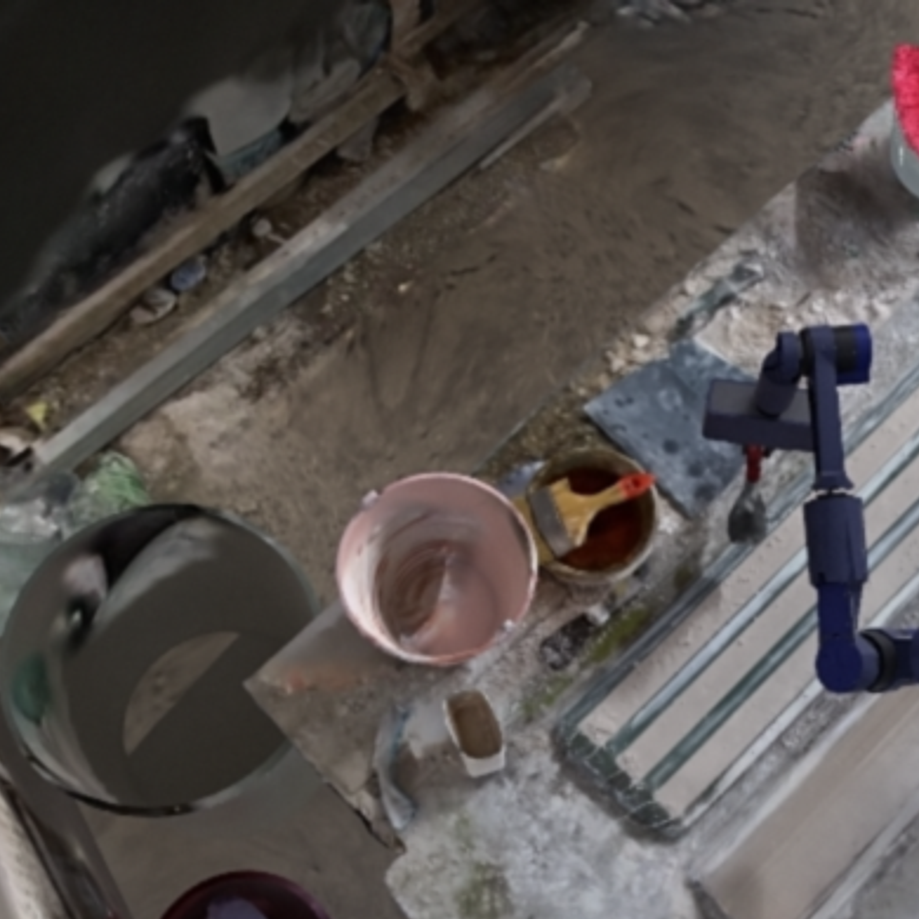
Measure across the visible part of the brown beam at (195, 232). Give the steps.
Actual span ≈ 10.4 cm
Opposite edges: (184, 216), (216, 261)
Apparent span = √((216 - 184)² + (261 - 216)²) = 55 px
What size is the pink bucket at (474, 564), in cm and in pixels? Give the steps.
Actual span ≈ 23.6 cm
Opposite edges: (337, 569), (536, 569)
Apparent span = 536 - 337 = 199 px
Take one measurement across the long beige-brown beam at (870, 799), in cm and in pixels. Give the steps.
Actual span ≈ 16.2 cm
Opposite edges: (807, 742), (906, 831)
Apparent span = √((906 - 807)² + (831 - 742)²) = 133 px
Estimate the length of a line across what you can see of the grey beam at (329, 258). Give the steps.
Actual span ≈ 134.7 cm
Opposite edges: (2, 492), (584, 76)
Apparent span = √((584 - 2)² + (492 - 76)²) = 715 px
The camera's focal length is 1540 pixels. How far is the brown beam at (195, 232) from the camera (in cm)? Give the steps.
Distance = focal length · actual span / apparent span = 1540 · 10.4 / 55 = 291.2 cm
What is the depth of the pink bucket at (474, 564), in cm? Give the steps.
Distance = focal length · actual span / apparent span = 1540 · 23.6 / 199 = 182.6 cm
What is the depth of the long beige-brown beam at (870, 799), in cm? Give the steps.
Distance = focal length · actual span / apparent span = 1540 · 16.2 / 133 = 187.6 cm
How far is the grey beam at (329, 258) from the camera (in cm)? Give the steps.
Distance = focal length · actual span / apparent span = 1540 · 134.7 / 715 = 290.1 cm
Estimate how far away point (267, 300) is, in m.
2.846
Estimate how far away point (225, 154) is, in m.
2.821
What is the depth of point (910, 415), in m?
2.062
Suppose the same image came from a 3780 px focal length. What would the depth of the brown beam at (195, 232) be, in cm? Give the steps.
Distance = focal length · actual span / apparent span = 3780 · 10.4 / 55 = 714.8 cm
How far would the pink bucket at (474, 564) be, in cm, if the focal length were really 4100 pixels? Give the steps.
Distance = focal length · actual span / apparent span = 4100 · 23.6 / 199 = 486.2 cm
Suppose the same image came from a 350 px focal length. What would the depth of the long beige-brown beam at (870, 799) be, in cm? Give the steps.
Distance = focal length · actual span / apparent span = 350 · 16.2 / 133 = 42.6 cm
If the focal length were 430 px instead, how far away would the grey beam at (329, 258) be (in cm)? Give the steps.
Distance = focal length · actual span / apparent span = 430 · 134.7 / 715 = 81.0 cm
